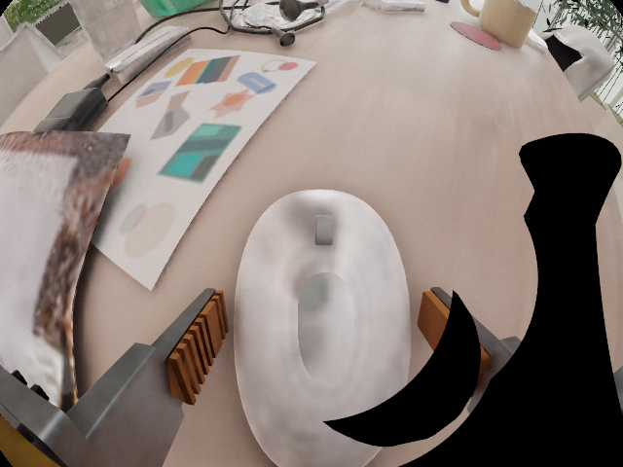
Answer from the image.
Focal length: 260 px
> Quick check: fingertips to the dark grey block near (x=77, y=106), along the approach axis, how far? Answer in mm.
97 mm
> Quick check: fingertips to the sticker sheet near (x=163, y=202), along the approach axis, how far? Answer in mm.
58 mm
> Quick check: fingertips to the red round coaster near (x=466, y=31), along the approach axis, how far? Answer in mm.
250 mm
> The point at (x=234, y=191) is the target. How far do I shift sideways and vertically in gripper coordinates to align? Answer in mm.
47 mm left, 36 mm up
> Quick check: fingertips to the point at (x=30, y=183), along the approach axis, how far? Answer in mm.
41 mm
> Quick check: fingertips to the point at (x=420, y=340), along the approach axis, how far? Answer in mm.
16 mm
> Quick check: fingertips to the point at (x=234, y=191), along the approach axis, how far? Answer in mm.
64 mm
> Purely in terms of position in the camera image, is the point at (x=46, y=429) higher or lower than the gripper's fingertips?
lower
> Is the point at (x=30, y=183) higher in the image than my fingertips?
yes
